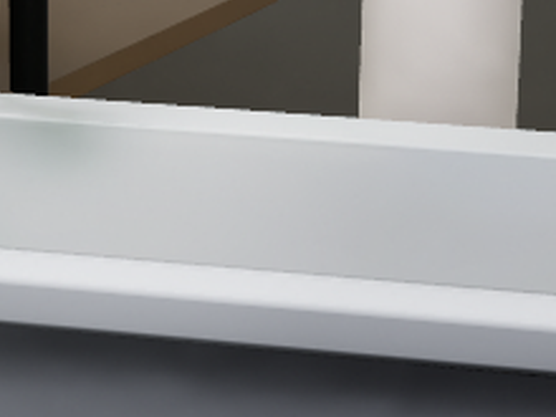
(1) How far into the scene is the soap pump bottle seen at (453, 8), counting from the camera (m)?
Solution: roughly 1.098 metres
(2) From the camera, how far is the surface at (547, 342) (m)?
Solution: roughly 1.022 metres
(3) Please tell me the depth of the surface at (418, 337) as seen from the camera. (in m)
Solution: roughly 1.033 metres
(4) So how far is the soap pump bottle seen at (453, 8) from the surface at (66, 362) (m)?
Solution: roughly 0.202 metres
(5) Tell me: the surface at (188, 1) or the surface at (66, 362), which is nearer the camera?
Solution: the surface at (66, 362)
